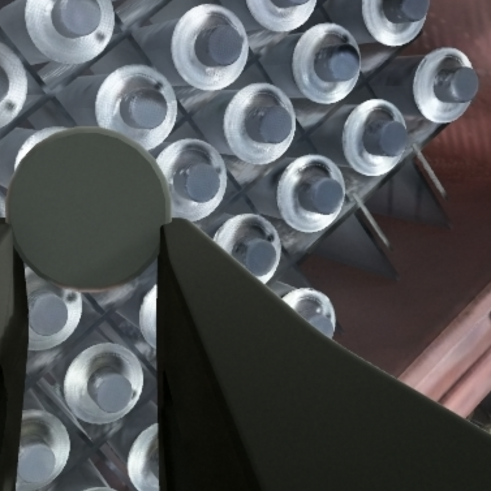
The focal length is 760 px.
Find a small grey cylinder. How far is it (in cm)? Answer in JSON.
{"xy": [80, 238], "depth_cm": 6.8}
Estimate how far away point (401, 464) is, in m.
0.028
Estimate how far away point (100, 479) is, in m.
0.321
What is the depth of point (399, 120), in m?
0.329
